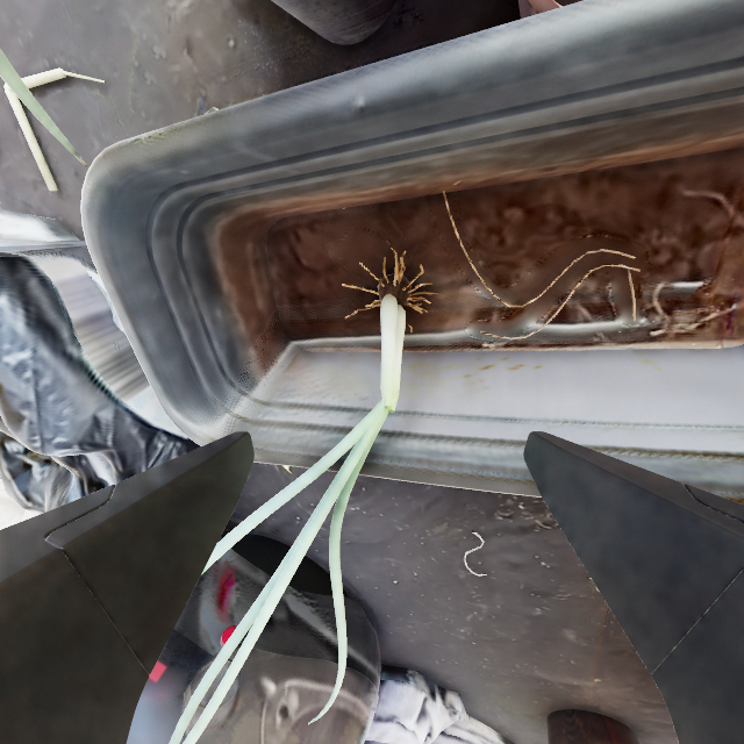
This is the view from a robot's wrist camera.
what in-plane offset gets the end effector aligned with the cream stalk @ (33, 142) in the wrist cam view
24.9 cm to the left / 11.0 cm up
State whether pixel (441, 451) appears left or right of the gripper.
Right
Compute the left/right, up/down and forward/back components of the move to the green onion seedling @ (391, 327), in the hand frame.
0.4 cm to the right / 1.4 cm up / 7.0 cm forward
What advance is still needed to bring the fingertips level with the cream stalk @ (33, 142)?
19.7 cm
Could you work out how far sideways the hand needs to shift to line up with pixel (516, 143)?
4.3 cm to the right
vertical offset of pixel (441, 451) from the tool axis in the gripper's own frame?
3.2 cm down
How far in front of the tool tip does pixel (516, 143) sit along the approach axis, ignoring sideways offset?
5.1 cm
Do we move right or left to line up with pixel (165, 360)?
Left
